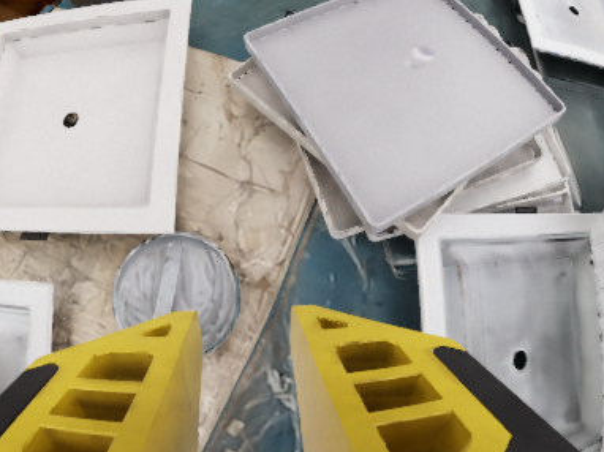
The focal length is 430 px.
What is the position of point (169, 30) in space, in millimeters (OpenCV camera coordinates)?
(-72, -108, 210)

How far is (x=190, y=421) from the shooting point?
77 mm

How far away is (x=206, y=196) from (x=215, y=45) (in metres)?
0.11

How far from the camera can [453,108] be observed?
0.616 ft

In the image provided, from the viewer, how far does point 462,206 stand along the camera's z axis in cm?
20.5

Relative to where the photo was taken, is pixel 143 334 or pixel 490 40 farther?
pixel 490 40

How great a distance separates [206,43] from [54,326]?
201 millimetres

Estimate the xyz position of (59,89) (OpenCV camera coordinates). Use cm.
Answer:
(-14.8, -8.1, 22.0)

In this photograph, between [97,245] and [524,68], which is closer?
[524,68]

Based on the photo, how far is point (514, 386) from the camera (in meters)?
0.20

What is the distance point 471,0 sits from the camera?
11.10 inches

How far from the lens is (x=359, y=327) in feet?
0.26

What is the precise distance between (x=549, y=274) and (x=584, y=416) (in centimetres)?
9.2

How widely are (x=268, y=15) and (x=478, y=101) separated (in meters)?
0.16

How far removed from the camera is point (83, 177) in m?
0.21

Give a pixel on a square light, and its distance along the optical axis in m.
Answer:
[8, 120], 0.213 m

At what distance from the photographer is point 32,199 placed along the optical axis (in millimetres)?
201

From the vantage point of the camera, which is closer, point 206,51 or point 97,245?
point 97,245

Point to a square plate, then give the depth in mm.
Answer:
(405, 103), 189 mm
